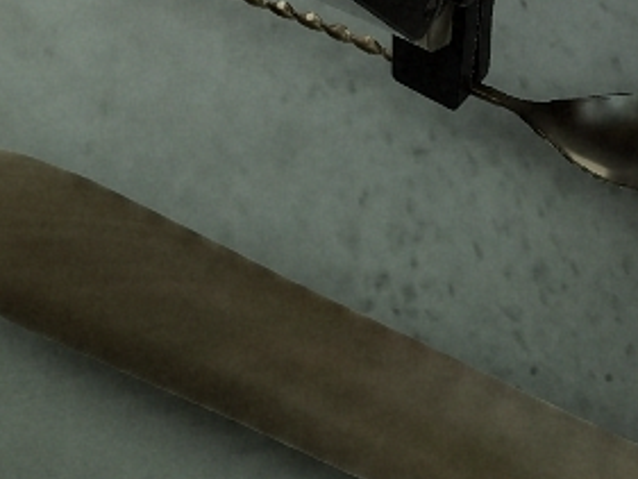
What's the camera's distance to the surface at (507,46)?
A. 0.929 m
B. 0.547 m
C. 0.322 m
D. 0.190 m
C. 0.322 m
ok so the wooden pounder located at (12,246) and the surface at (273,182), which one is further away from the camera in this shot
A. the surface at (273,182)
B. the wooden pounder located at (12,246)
A. the surface at (273,182)
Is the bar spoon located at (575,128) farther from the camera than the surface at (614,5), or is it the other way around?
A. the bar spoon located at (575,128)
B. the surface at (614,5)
B. the surface at (614,5)
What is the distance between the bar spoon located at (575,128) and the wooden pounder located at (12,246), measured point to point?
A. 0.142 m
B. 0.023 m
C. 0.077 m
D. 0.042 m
A. 0.142 m
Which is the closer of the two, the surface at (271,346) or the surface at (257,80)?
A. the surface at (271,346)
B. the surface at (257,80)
A. the surface at (271,346)
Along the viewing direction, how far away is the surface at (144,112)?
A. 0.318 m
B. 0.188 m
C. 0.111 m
A. 0.318 m
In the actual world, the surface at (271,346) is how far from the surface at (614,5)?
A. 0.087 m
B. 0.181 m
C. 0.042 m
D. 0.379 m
B. 0.181 m
